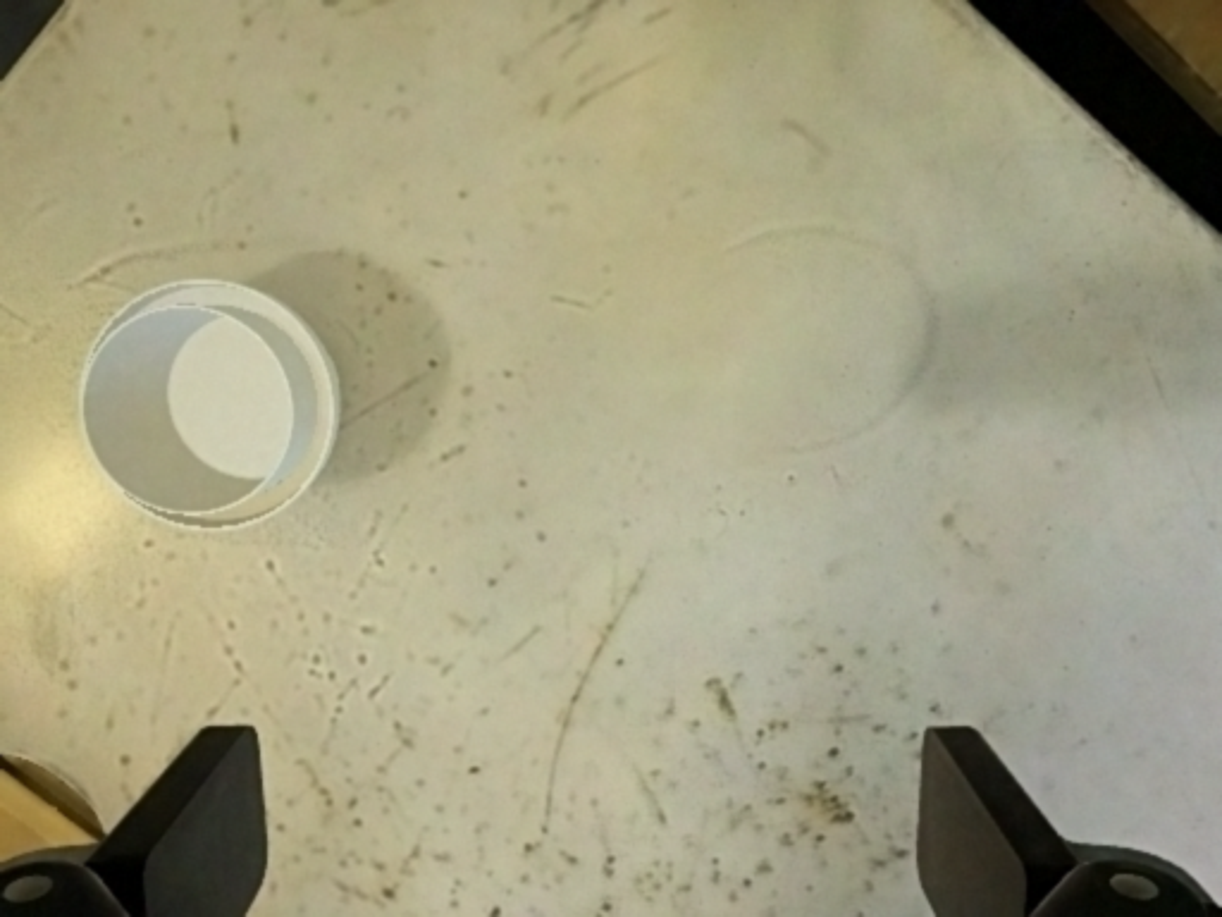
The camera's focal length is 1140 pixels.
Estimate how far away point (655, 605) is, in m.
0.39
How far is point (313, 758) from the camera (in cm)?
39.4
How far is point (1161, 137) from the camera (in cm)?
130.1
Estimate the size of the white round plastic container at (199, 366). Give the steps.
Actual size ≈ 6.9 cm
Edge pixels: (79, 404), (338, 404)
Size in pixels = 338 - 79 = 259 px
